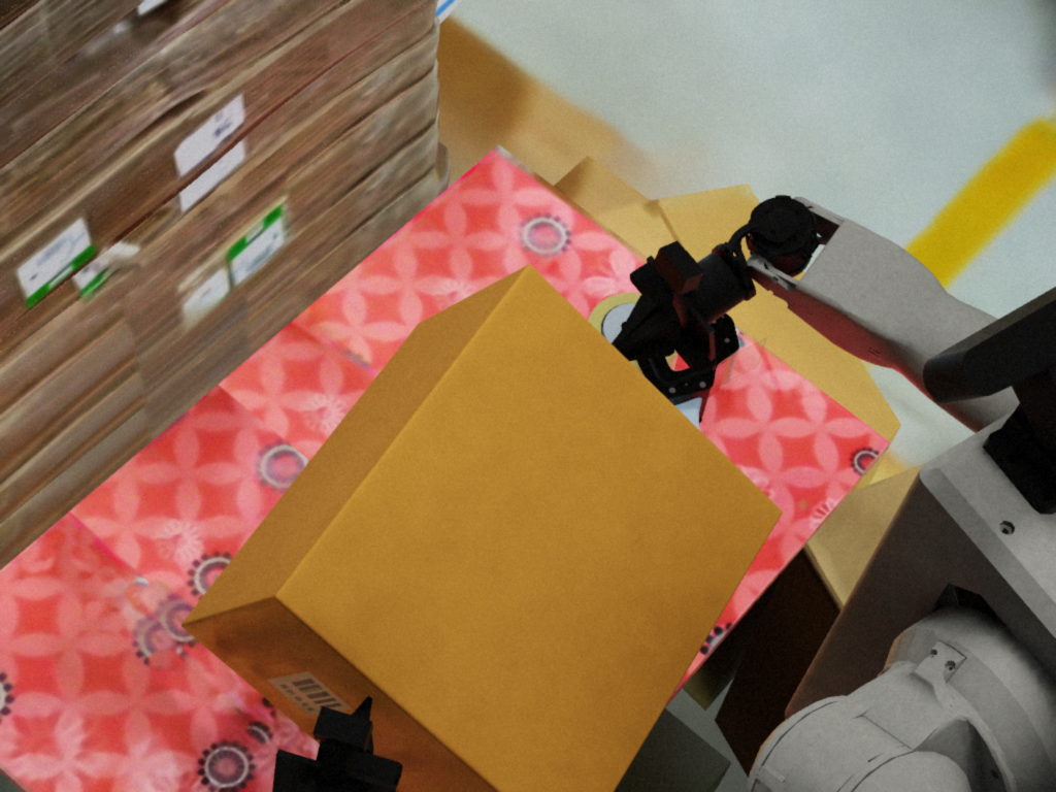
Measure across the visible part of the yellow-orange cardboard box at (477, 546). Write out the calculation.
Actual span ≈ 41.0 cm
Edges: (333, 432), (670, 698)
Span in the image = √((670 − 333)² + (698 − 432)²) = 429 px
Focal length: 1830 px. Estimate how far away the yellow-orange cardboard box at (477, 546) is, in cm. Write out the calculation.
Distance from the camera = focal length × actual span / span in the image = 1830 × 41.0 / 429 = 174.9 cm
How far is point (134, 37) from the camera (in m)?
1.691
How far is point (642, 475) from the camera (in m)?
1.729
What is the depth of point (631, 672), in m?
1.675
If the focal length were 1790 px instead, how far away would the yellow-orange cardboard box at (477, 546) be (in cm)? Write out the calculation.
Distance from the camera = focal length × actual span / span in the image = 1790 × 41.0 / 429 = 171.1 cm
